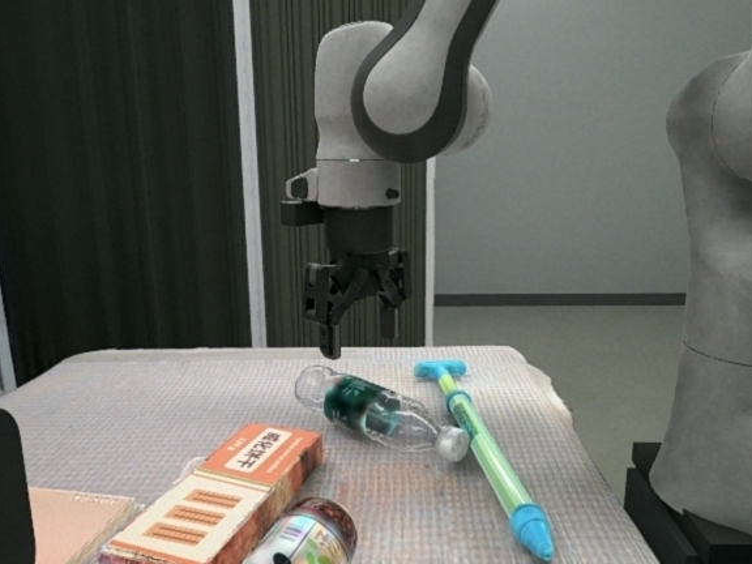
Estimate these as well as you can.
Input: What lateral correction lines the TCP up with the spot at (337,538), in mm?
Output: 45mm left
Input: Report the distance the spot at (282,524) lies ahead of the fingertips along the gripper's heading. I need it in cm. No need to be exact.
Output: 34cm
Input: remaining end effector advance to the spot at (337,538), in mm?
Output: 334mm
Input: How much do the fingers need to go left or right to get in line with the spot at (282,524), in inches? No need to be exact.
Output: 3in left
